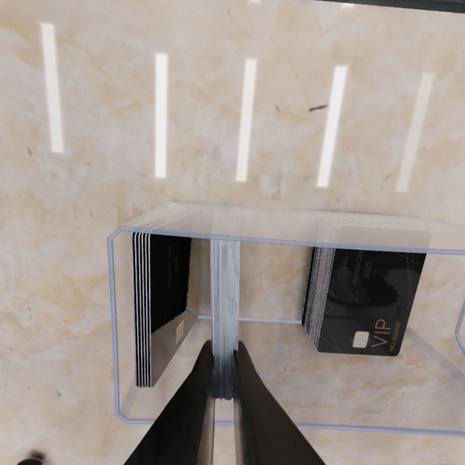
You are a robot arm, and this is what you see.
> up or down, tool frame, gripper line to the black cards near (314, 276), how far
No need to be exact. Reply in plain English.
About 4 centimeters up.
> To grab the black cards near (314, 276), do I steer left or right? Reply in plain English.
That's right.
